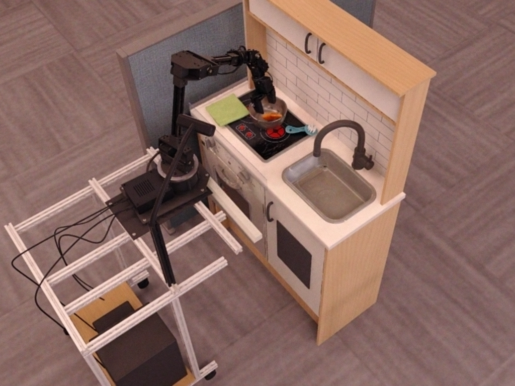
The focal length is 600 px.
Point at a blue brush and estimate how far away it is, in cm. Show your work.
Location: (307, 128)
Edge pixels: (285, 129), (317, 129)
Apparent size = 317 - 285 = 32 px
True size ≈ 9.8 cm
Depth = focal length · true size / apparent size = 600 · 9.8 / 32 = 183.8 cm
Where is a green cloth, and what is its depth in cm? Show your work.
Location: (219, 108)
Edge pixels: (212, 118), (242, 103)
Apparent size = √((242 - 212)² + (118 - 103)²) = 34 px
True size ≈ 11.0 cm
Depth = focal length · true size / apparent size = 600 · 11.0 / 34 = 194.1 cm
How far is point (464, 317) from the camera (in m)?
2.112
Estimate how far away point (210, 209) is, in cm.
229.8
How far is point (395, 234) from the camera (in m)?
2.339
